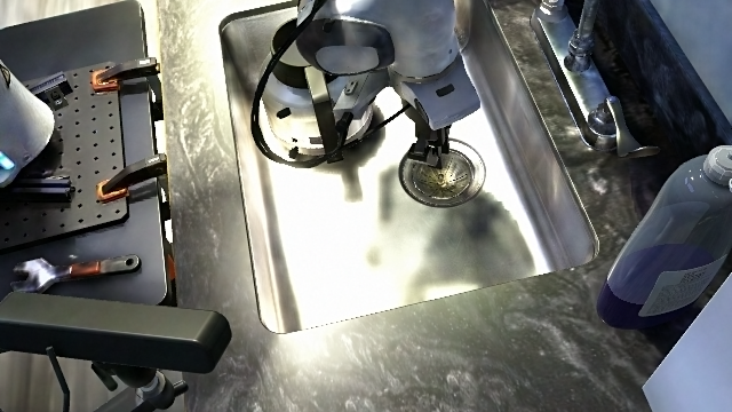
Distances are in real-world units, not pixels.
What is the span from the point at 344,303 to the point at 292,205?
17.8 cm

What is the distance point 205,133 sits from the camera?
921mm

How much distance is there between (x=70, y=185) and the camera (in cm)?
97.4

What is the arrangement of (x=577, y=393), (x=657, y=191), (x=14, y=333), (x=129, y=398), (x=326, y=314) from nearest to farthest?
1. (x=14, y=333)
2. (x=129, y=398)
3. (x=577, y=393)
4. (x=657, y=191)
5. (x=326, y=314)

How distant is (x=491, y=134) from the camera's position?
1063 millimetres

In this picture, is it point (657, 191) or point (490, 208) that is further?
point (490, 208)

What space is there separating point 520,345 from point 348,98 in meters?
0.359

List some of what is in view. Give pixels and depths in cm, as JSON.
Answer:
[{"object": "dish soap bottle", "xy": [669, 248], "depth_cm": 58.8}, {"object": "faucet", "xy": [572, 82], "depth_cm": 88.7}, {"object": "wrench", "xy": [37, 269], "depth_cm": 92.4}]

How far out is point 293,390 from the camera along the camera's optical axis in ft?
2.381

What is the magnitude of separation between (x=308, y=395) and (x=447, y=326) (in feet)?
0.534

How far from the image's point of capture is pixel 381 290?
94.1cm

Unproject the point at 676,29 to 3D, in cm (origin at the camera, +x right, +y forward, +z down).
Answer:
(36.0, 81.7, -20.5)

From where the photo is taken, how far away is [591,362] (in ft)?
2.352

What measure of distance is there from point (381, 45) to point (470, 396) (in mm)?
377

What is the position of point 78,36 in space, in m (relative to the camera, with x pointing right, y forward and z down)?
(-0.480, 1.175, -0.284)

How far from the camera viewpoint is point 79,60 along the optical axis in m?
1.144

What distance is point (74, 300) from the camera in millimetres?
487

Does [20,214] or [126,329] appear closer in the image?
[126,329]
